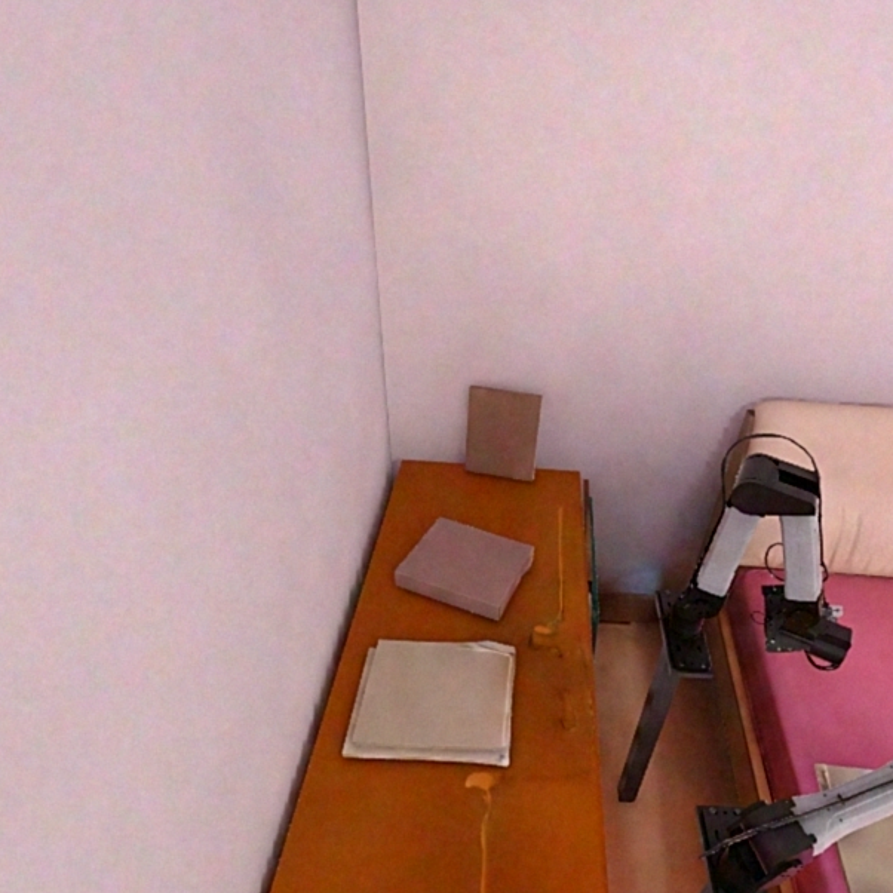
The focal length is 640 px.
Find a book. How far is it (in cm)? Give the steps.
Pixel: (478, 684)
Opposite edges: (365, 691), (511, 697)
Span in pixels = √((511 - 365)² + (697 - 691)²) = 146 px
Actual span ≈ 26.3 cm
Distance = focal length · actual span / span in pixels = 640 · 26.3 / 146 = 115.3 cm
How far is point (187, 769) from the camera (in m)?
0.69
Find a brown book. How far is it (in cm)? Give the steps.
Pixel: (509, 420)
Opposite edges: (467, 429), (538, 437)
Span in pixels = √((538 - 467)² + (437 - 429)²) = 71 px
Actual span ≈ 18.6 cm
Distance = focal length · actual span / span in pixels = 640 · 18.6 / 71 = 167.7 cm
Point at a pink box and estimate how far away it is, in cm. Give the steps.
Pixel: (479, 564)
Opposite edges: (412, 549), (517, 584)
Span in pixels = √((517 - 412)² + (584 - 549)²) = 111 px
Actual span ≈ 24.9 cm
Distance = focal length · actual span / span in pixels = 640 · 24.9 / 111 = 143.6 cm
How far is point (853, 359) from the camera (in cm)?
157.0
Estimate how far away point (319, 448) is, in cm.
110.0
